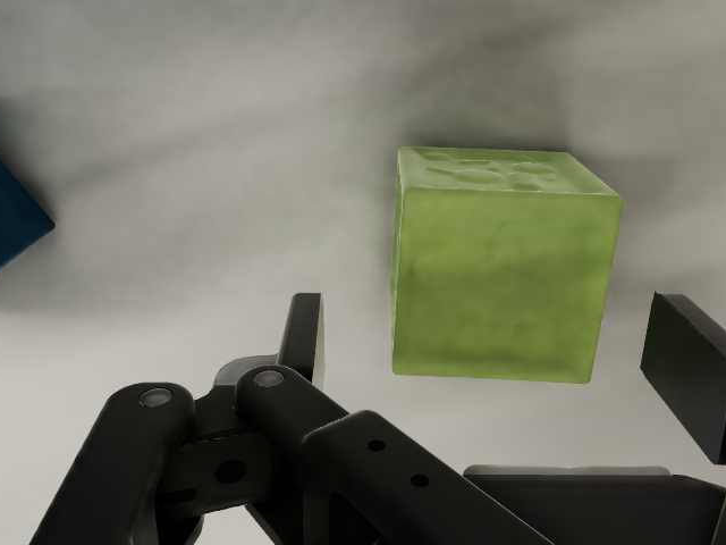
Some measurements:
[INFO] camera-to-pixel (440, 119) distance: 21.2 centimetres
[INFO] the yellow-green block at (522, 220) depth: 16.8 centimetres
[INFO] Euclidean distance the yellow-green block at (522, 220) to pixel (294, 18): 9.3 centimetres
[INFO] range to pixel (611, 93): 20.8 centimetres
[INFO] pixel (357, 369) distance from pixel (701, 241): 12.5 centimetres
[INFO] sensor-to-pixel (357, 369) distance: 24.7 centimetres
